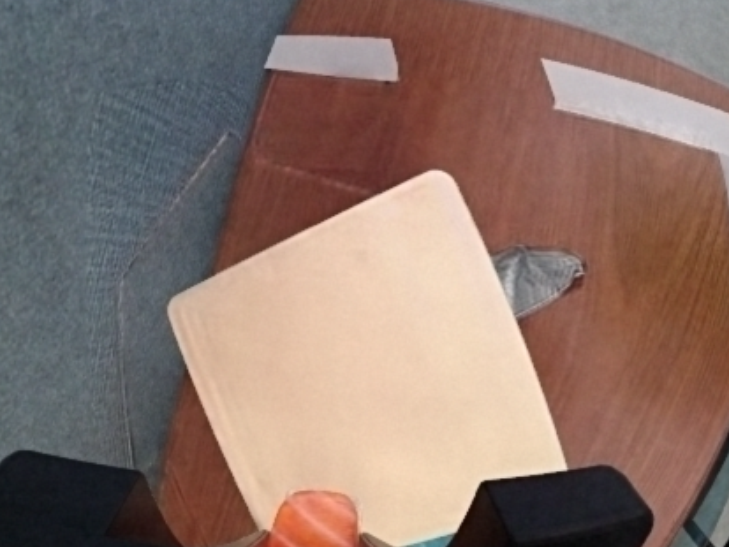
Which is the far one, the spot at pixel [652, 18] or the spot at pixel [138, 391]?
A: the spot at pixel [652, 18] B: the spot at pixel [138, 391]

A

What distance separates the spot at pixel [367, 231] from the camera?
A: 18.6cm B: 11.4cm C: 7.0cm

A

Taking 50cm as the threshold, is the spot at pixel [32, 423] beyond it from the camera?
A: Yes B: No

B

How far into the scene is the spot at pixel [217, 6], counting from the camera?
A: 15.1cm B: 9.7cm C: 23.5cm D: 6.3cm

C

I want to know how far the spot at pixel [580, 459] is from the camera.
A: 26.0cm B: 14.4cm

A

i need the depth for the spot at pixel [726, 352]
A: 13.0cm B: 23.8cm

B

